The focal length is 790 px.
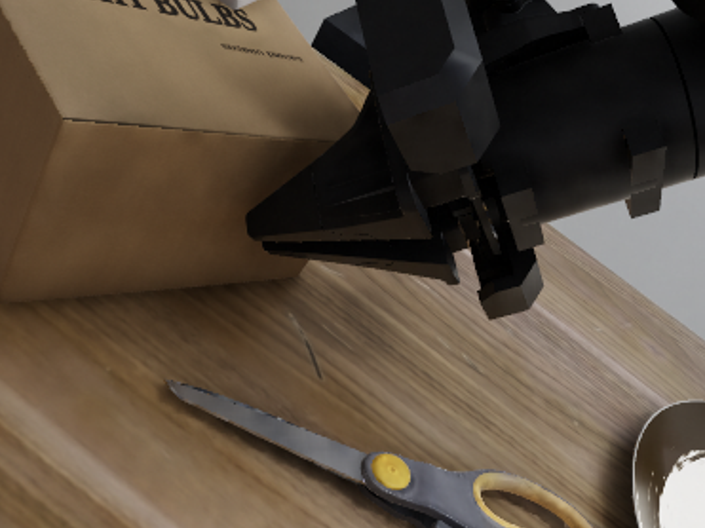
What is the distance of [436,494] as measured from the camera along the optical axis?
31.0 centimetres

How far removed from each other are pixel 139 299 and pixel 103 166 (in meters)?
0.08

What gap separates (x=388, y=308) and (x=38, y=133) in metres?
0.21

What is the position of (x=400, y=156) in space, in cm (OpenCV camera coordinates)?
(1.5, -3.4, 25.6)

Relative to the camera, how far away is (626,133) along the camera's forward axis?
254 mm

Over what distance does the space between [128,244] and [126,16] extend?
88 mm

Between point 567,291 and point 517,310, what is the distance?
0.572 ft

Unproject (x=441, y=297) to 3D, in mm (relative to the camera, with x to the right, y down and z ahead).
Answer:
(49, 19, 441)

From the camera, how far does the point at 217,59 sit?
0.32 m

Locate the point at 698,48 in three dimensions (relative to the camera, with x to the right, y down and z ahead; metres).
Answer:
(0.106, -0.066, 0.252)

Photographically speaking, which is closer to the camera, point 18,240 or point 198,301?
point 18,240

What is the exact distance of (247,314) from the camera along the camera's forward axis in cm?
35.3

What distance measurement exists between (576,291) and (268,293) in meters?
0.24

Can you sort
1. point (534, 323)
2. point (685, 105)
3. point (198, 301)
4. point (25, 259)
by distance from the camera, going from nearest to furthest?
point (685, 105) < point (25, 259) < point (198, 301) < point (534, 323)

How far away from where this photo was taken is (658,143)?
25.0 cm

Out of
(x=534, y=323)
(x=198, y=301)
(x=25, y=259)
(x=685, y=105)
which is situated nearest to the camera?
(x=685, y=105)

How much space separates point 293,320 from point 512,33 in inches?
6.32

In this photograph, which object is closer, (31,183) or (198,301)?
(31,183)

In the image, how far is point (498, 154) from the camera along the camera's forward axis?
26.4 centimetres

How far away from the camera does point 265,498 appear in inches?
11.30

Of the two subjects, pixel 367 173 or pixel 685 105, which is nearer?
pixel 685 105

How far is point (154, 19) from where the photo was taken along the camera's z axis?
0.32 meters

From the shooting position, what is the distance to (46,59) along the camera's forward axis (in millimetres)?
257
